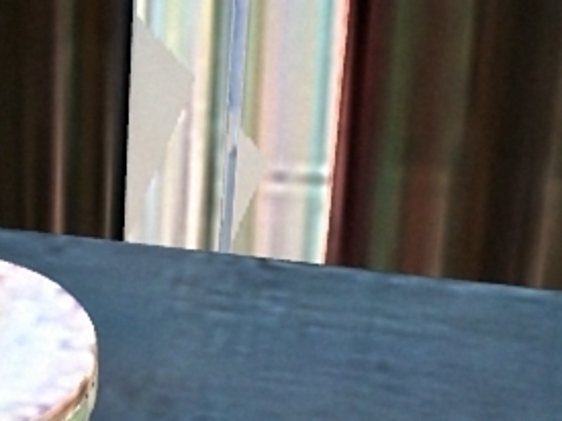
**Find the distance between the surface at (403, 289) and the camera. I need it in m. Roughly is fine.**
0.55 meters

**Tell me which of the surface at (52, 325) and the surface at (205, 268) sits nearer to the lens.**
the surface at (52, 325)

**Can you tell how far the surface at (334, 291) is from the camera (m)? Roughly is fine.**
0.55 meters

**So how far away from us is the surface at (84, 270) in this picture (m)? Roughly is fine.**
0.55 meters

**How far is the surface at (348, 334) located from the surface at (52, 325) (m)? Roughly is fine.**
0.10 meters

**depth from camera for the surface at (348, 334)
I need it in m. Roughly is fine.**
0.54 meters

**How far does the camera sit from the surface at (240, 338) (m)? Roughly is fine.**
0.53 meters

